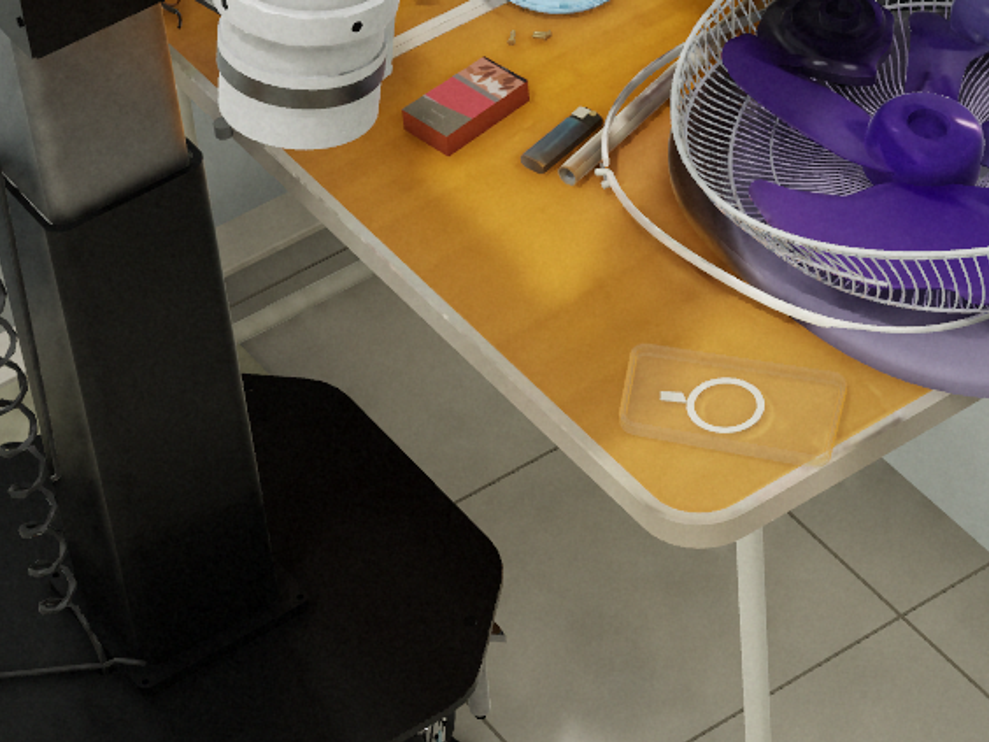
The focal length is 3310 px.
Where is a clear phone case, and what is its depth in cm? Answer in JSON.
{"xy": [805, 397], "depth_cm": 246.7}
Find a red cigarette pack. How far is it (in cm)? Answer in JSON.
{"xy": [472, 116], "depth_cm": 268.8}
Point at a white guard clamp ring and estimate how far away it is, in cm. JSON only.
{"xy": [672, 244], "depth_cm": 256.5}
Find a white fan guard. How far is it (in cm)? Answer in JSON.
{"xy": [742, 221], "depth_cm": 247.6}
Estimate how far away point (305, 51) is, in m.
2.037
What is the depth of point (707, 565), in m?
3.308
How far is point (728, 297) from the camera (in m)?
2.551
